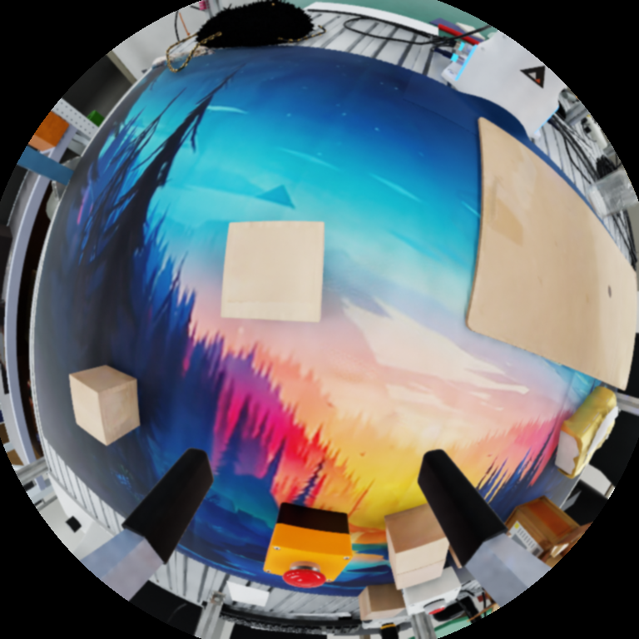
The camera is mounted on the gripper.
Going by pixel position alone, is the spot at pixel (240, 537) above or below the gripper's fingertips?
below
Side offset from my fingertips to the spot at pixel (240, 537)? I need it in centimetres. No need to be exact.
left: 10
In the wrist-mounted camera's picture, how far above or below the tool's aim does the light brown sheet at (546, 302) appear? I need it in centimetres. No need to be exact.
up: 7
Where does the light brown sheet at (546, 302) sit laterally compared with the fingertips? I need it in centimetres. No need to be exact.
right: 26
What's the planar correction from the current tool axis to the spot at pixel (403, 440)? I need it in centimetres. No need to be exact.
right: 8, down: 6
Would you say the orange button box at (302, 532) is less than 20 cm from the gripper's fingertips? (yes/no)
yes
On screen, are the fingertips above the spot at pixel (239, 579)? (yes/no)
yes
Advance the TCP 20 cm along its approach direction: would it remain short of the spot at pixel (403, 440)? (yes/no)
no
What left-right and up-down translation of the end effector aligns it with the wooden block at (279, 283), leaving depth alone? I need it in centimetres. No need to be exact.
left: 2, up: 8
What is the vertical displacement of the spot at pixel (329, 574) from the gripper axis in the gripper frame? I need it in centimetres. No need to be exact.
down: 20
